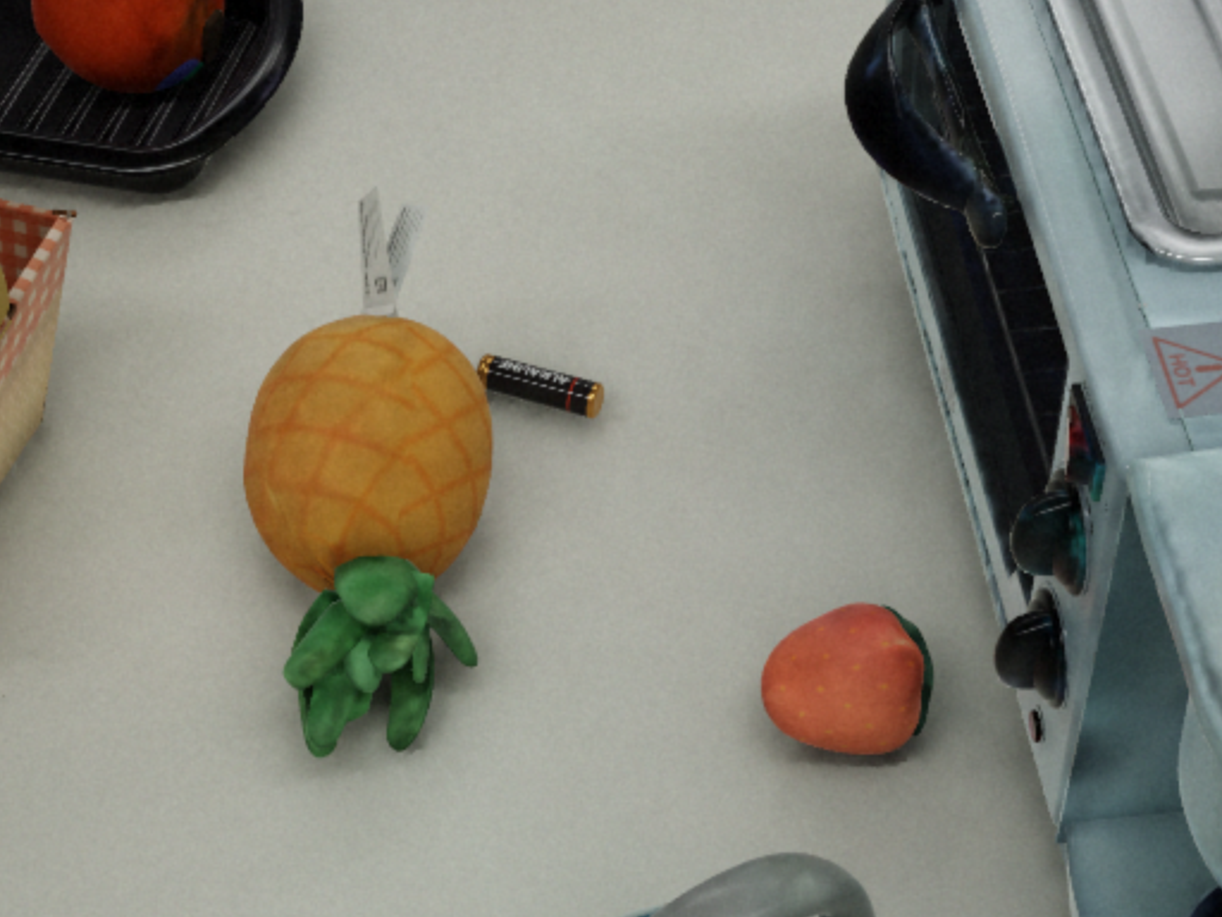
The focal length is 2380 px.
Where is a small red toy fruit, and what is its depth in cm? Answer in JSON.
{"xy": [829, 691], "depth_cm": 76.7}
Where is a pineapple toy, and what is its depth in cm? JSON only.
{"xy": [359, 483], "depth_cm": 80.2}
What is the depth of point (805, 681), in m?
0.77
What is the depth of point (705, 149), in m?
1.02
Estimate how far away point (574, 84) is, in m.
1.05
